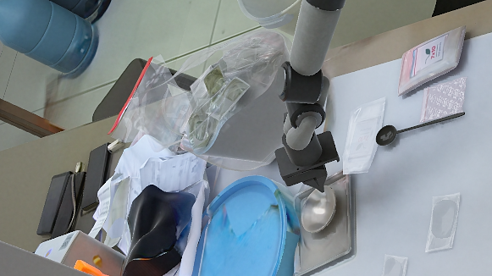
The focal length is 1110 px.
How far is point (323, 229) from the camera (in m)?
1.989
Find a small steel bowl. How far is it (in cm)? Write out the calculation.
Pixel: (315, 213)
Edges: (308, 231), (330, 187)
Apparent size = √((330 − 308)² + (231 − 187)²) = 49 px
True size ≈ 8.9 cm
Depth = focal length × true size / apparent size = 1110 × 8.9 / 49 = 201.6 cm
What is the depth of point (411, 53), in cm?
195.7
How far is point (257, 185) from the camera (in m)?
2.166
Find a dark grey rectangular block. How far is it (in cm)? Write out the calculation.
Pixel: (96, 160)
Edges: (91, 208), (102, 144)
Apparent size = √((102 − 91)² + (208 − 144)²) = 65 px
True size ≈ 16.5 cm
Depth = focal length × true size / apparent size = 1110 × 16.5 / 65 = 281.8 cm
